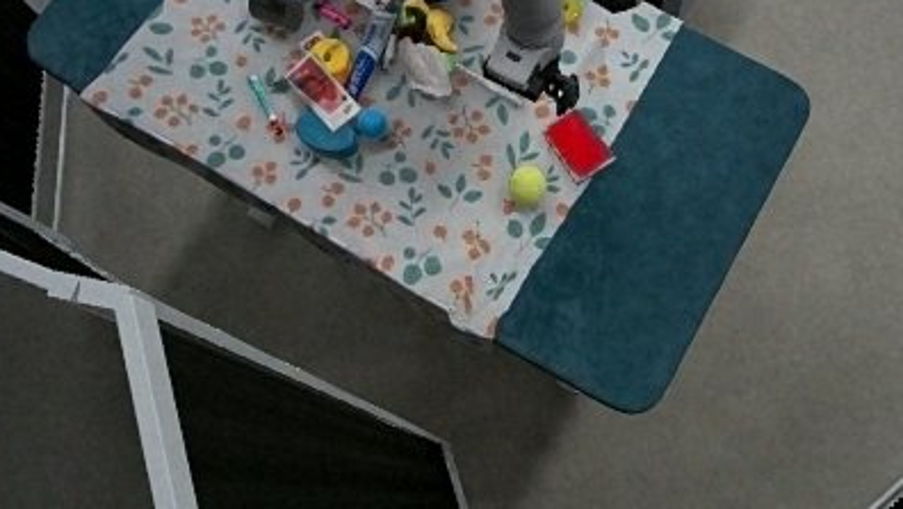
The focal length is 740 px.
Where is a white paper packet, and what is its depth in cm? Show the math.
Pixel: (429, 60)
Endpoints: (418, 43), (432, 95)
Size in the image = sqrt((432 - 418)^2 + (95 - 43)^2) = 54 px
Actual size: about 10.4 cm
Depth = focal length * actual size / size in the image = 740 * 10.4 / 54 = 142.5 cm
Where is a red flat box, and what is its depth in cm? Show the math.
Pixel: (575, 147)
Endpoints: (559, 158), (597, 133)
Size in the image = sqrt((597 - 559)^2 + (158 - 133)^2) = 45 px
Actual size: about 8.5 cm
Depth = focal length * actual size / size in the image = 740 * 8.5 / 45 = 139.8 cm
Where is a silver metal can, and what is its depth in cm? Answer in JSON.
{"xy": [270, 3], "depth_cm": 136.3}
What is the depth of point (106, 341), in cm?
205.1
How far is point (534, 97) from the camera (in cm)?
107.0
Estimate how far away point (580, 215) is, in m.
1.339
